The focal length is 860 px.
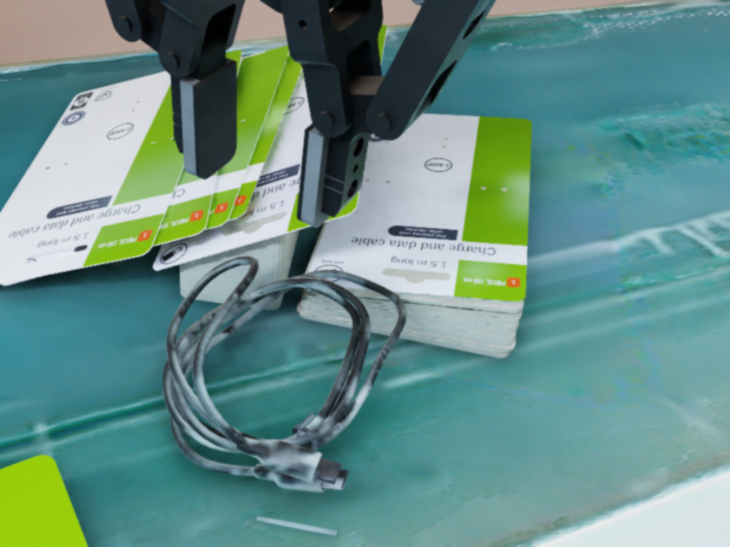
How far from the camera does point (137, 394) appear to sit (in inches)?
14.05

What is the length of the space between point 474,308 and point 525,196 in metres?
0.094

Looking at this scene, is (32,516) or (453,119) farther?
(453,119)

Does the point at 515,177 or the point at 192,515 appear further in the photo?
the point at 515,177

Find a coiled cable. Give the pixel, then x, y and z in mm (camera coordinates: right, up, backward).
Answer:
[286,466], at (-27, -65, -292)

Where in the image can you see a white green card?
[108, 200]

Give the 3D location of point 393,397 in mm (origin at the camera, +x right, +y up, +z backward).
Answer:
(12, -54, -371)

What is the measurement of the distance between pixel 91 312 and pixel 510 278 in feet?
0.627

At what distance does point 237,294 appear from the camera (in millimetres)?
321

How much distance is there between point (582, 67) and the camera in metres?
0.628

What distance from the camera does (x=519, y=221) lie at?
431 millimetres

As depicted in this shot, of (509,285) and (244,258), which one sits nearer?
(244,258)

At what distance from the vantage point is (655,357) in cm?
40.8

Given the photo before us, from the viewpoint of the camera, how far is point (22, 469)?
29.0 centimetres

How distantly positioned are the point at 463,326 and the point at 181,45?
0.187 meters

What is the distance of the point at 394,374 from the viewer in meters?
0.381

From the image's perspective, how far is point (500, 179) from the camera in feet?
1.527

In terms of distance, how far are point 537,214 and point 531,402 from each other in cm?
14.2

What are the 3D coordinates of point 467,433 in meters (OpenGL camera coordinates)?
(0.043, -0.067, -0.361)
